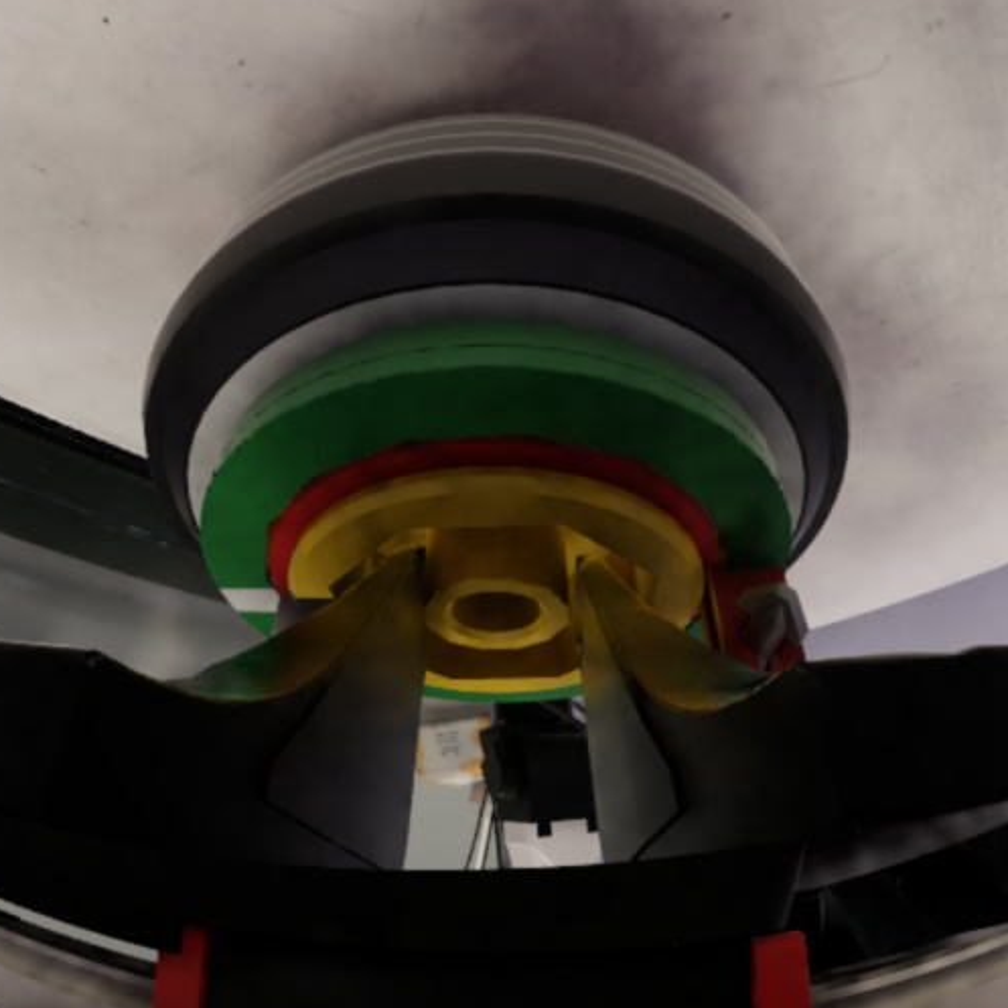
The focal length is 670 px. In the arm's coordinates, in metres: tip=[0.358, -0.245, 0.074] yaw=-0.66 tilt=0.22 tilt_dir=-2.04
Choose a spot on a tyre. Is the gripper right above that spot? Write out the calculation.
Tyre: pixel (599, 197)
Going straight down, the gripper lands at: (484, 265)
Gap right in the image: about 0.020 m
Gap up in the image: about 0.071 m
Image right, in the arm's axes = (cos(yaw), sin(yaw)) = (cos(-0.66), sin(-0.66)) = (0.790, -0.613)
Image up, in the arm's axes = (-sin(yaw), cos(yaw)) = (0.613, 0.790)
Move = gap right * image right + gap up * image up = 0.020 * (0.790, -0.613) + 0.071 * (0.613, 0.790) = (0.059, 0.044) m
Target = tip + move = (0.358, -0.245) + (0.059, 0.044) = (0.417, -0.201) m
Length of the move = sqrt(0.059^2 + 0.044^2) = 0.074 m
Lined up (within 0.02 m)? 0.074 >= 0.02, so no
